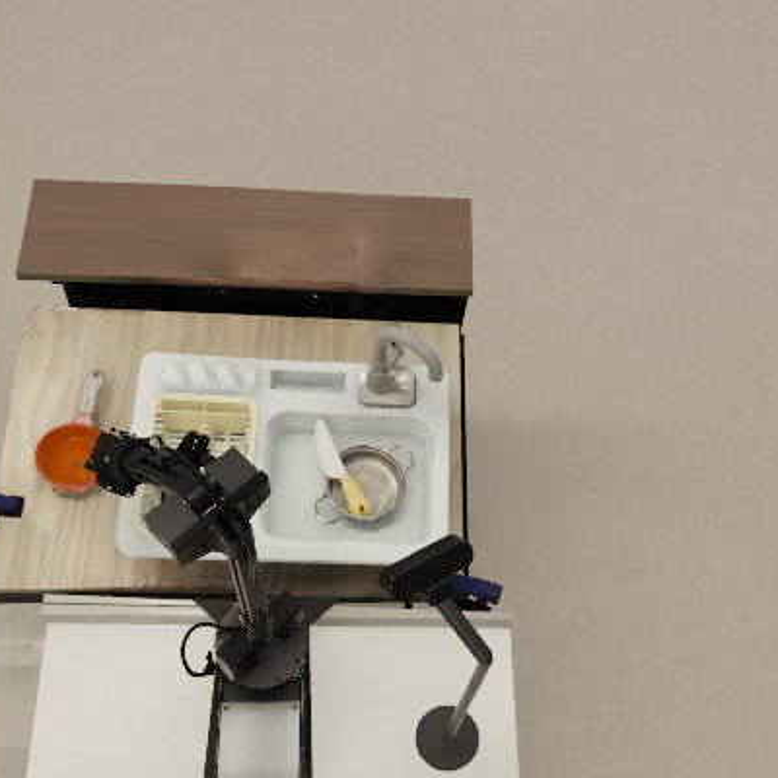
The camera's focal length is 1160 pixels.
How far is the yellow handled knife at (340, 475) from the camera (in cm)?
143.2
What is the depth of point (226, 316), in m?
1.602
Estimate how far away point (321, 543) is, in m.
1.372
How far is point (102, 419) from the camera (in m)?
1.511
